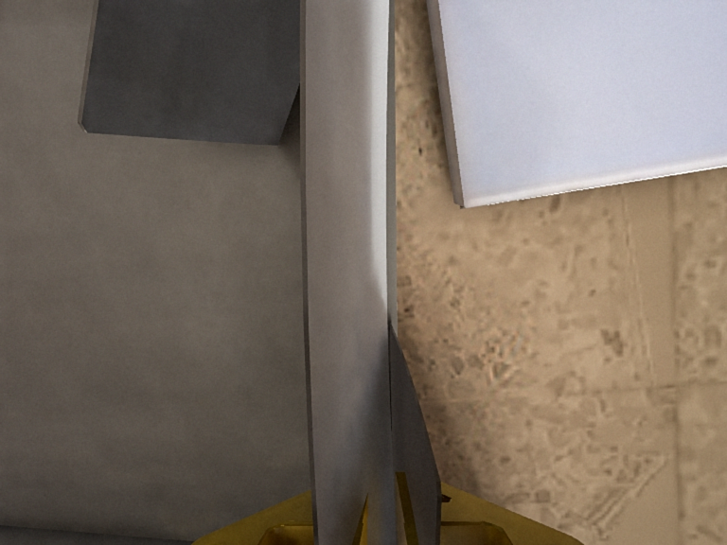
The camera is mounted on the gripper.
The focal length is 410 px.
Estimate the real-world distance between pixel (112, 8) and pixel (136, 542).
16.0 cm
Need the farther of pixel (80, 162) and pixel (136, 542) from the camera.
pixel (136, 542)
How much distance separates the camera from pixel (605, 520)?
19.5 cm
